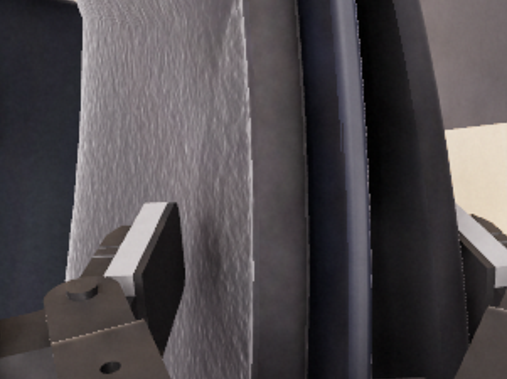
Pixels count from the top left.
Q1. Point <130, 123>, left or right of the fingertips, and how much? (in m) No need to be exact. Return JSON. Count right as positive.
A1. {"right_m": -0.06}

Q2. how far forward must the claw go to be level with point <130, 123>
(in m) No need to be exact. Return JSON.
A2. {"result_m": 0.08}

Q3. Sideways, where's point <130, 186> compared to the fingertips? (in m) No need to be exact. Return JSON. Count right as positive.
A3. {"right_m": -0.06}

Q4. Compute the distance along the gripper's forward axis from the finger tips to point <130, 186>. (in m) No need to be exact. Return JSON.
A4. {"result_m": 0.08}

